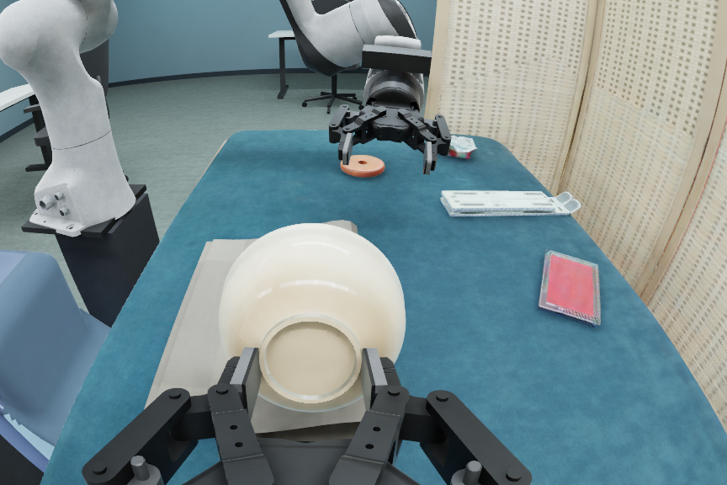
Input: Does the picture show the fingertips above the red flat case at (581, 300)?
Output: nope
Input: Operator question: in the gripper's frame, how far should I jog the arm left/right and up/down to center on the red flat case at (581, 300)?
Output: right by 0.341 m / down by 0.065 m
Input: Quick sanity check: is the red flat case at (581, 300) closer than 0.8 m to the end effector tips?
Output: yep
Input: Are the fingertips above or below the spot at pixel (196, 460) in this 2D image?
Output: above
